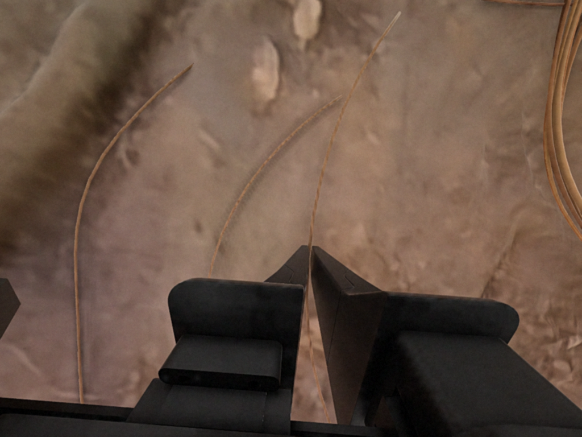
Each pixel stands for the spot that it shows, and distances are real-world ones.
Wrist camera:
The spot at pixel column 221, row 254 and the spot at pixel column 141, row 72 sit about 18.5 cm from each other.
As for the spot at pixel column 139, row 294 and the spot at pixel column 273, row 42, the farther away is the spot at pixel column 139, row 294.
From the viewpoint of this photo, the spot at pixel column 221, row 254 is 17.3 cm away.
The distance between the camera and the spot at pixel column 194, row 223 comes out to 17.3 cm.
The spot at pixel column 139, row 294 and the spot at pixel column 273, row 42 are 27.7 cm apart.
In this image, the depth of the spot at pixel column 562, row 89 is roughly 14.3 cm.
Looking through the camera, the spot at pixel column 91, row 89 is about 14.8 cm away.
